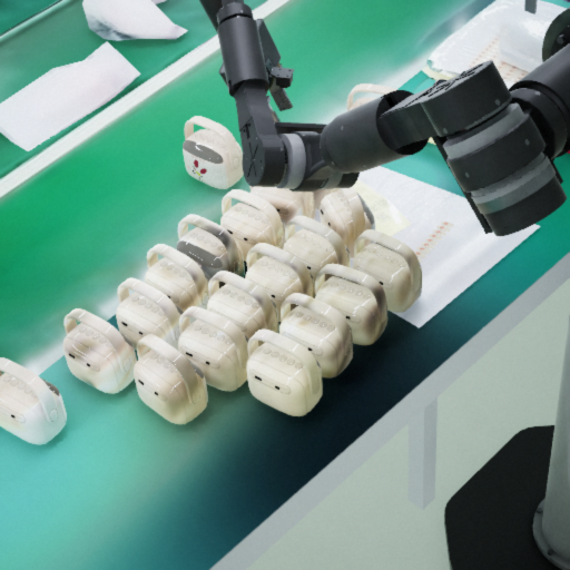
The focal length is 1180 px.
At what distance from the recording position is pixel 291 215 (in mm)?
1942

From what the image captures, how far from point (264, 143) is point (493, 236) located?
0.52m

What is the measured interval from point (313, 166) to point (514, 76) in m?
0.77

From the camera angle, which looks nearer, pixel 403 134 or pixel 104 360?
pixel 403 134

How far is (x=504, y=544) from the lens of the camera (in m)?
2.34

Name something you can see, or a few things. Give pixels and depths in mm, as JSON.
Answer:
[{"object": "white flat packet", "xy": [69, 102], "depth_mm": 2311}]

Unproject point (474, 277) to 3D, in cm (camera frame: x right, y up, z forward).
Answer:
(30.5, 1.2, 189.1)

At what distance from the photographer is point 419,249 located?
1.95 meters

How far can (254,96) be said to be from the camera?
1674 millimetres

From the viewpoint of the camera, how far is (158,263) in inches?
72.83

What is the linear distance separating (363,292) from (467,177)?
46.3 cm

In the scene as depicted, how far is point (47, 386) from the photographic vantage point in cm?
163.9

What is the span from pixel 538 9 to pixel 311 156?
0.97 metres

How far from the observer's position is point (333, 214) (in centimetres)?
190.7

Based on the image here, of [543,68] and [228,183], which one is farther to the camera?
[228,183]

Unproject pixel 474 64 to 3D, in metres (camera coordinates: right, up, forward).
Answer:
(0.369, 0.430, 2.290)

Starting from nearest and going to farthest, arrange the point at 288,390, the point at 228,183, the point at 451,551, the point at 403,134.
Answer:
the point at 403,134 → the point at 288,390 → the point at 228,183 → the point at 451,551

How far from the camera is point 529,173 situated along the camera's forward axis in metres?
1.31
